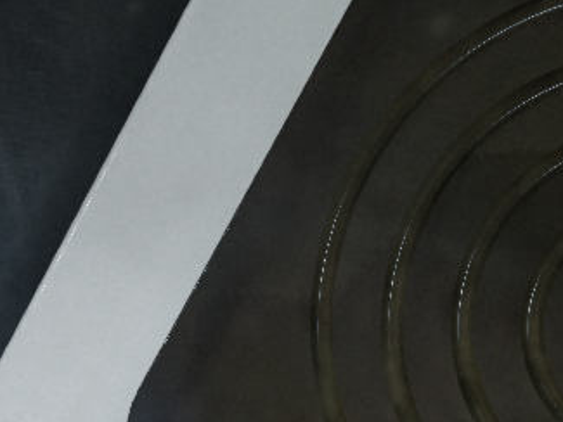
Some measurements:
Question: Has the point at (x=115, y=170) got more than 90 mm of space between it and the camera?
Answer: Yes

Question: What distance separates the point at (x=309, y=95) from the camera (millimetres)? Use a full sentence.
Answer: The range from the camera to the point at (x=309, y=95) is 169 mm.

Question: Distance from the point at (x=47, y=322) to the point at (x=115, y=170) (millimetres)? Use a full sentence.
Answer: The point at (x=115, y=170) and the point at (x=47, y=322) are 24 mm apart.

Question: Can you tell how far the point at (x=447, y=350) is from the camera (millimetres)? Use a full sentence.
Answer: From the lens, the point at (x=447, y=350) is about 165 mm away.

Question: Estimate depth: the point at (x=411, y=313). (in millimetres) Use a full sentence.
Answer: From the lens, the point at (x=411, y=313) is about 166 mm away.

